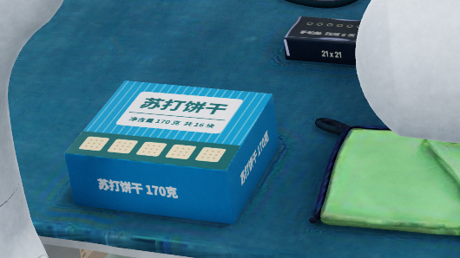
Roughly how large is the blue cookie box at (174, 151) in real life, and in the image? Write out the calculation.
Real span ≈ 18.5 cm
Opposite edges: (72, 142), (269, 160)
Apparent span = √((269 − 72)² + (160 − 142)²) = 198 px
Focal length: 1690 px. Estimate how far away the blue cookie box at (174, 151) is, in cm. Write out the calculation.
Distance = focal length × real span ÷ apparent span = 1690 × 18.5 ÷ 198 = 157.9 cm
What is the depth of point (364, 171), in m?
1.539
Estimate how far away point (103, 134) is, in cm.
157.3
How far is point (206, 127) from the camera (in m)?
1.559
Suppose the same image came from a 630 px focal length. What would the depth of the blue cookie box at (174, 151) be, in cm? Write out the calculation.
Distance = focal length × real span ÷ apparent span = 630 × 18.5 ÷ 198 = 58.9 cm
